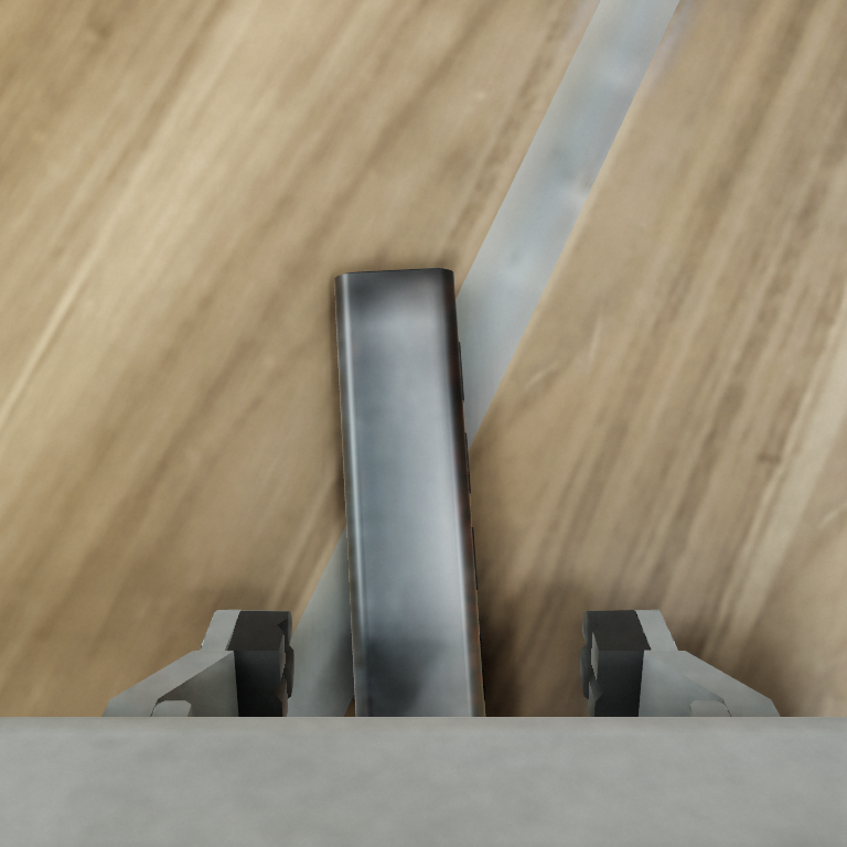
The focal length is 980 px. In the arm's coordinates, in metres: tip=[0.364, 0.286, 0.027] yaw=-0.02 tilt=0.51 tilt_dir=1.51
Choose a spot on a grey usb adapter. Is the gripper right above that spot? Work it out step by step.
Grey usb adapter: pixel (429, 539)
Going straight down, the gripper lands at: (435, 634)
Error right in the picture ≈ -0.001 m
Error up in the picture ≈ 0.020 m
Picture right, in the arm's axes = (cos(yaw), sin(yaw)) = (cos(-0.02), sin(-0.02)) = (1.000, -0.020)
Picture up, in the arm's axes = (-sin(yaw), cos(yaw)) = (0.020, 1.000)
Move = error right * picture right + error up * picture up = -0.001 * (1.000, -0.020) + 0.020 * (0.020, 1.000) = (-0.001, 0.020) m
New position = tip + move = (0.364, 0.286) + (-0.001, 0.020) = (0.363, 0.306) m
Distance to move = sqrt((-0.001)^2 + 0.020^2) = 0.02002 m
Lined up (within 0.02 m)? 0.02002 >= 0.02, so no
